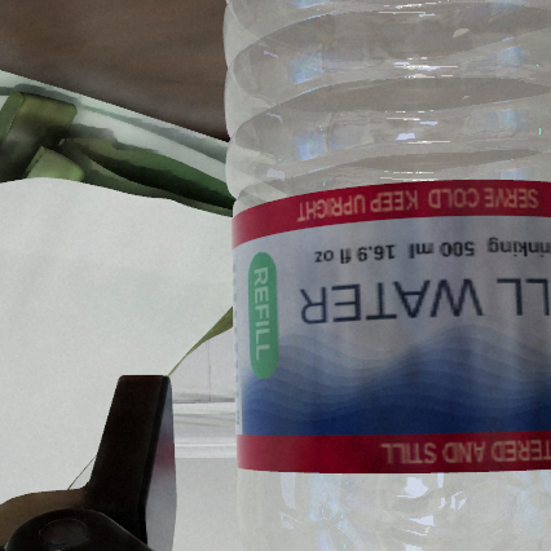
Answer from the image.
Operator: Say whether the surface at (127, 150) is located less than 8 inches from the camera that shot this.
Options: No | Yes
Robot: No
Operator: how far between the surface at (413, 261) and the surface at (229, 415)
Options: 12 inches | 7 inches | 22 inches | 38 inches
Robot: 38 inches
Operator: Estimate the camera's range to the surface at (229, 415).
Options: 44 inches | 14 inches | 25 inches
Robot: 44 inches
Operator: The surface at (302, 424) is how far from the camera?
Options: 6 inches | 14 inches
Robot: 6 inches
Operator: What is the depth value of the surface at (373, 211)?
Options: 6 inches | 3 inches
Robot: 6 inches
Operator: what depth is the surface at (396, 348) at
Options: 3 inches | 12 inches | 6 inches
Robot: 6 inches
